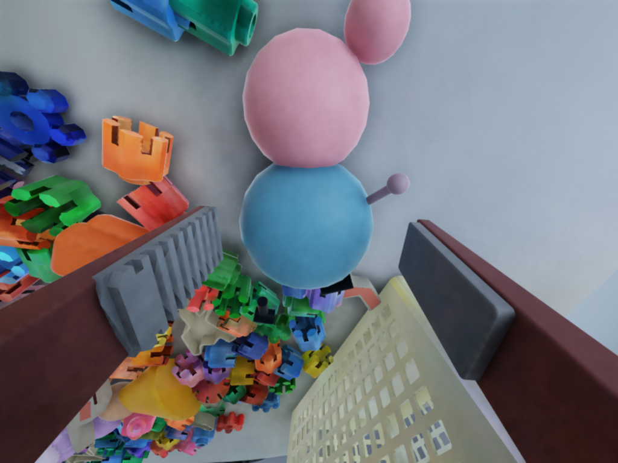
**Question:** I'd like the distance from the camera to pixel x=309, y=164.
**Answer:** 6.4 cm.

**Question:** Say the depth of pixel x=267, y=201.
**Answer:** 6.5 cm.

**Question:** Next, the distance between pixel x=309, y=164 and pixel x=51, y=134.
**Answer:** 8.5 cm.

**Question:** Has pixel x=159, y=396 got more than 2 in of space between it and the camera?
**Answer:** Yep.

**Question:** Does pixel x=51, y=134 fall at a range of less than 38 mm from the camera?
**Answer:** Nope.

